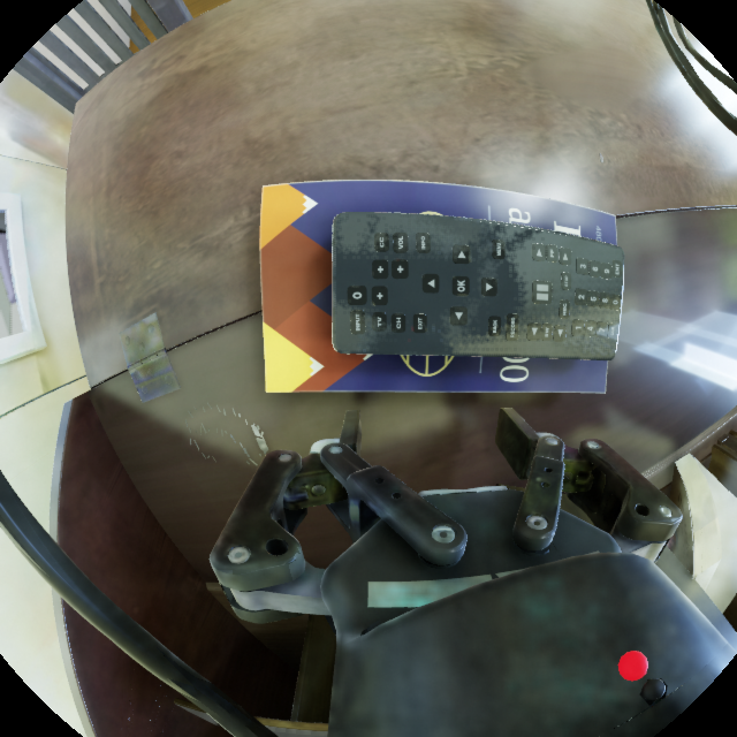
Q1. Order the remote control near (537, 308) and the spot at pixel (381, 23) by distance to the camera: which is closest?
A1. the remote control near (537, 308)

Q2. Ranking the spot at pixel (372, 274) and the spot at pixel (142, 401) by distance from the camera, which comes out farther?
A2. the spot at pixel (142, 401)

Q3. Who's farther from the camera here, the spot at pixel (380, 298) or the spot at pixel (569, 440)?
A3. the spot at pixel (569, 440)

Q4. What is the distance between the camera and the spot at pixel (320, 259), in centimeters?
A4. around 14.1 cm

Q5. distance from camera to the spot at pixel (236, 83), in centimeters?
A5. around 15.5 cm

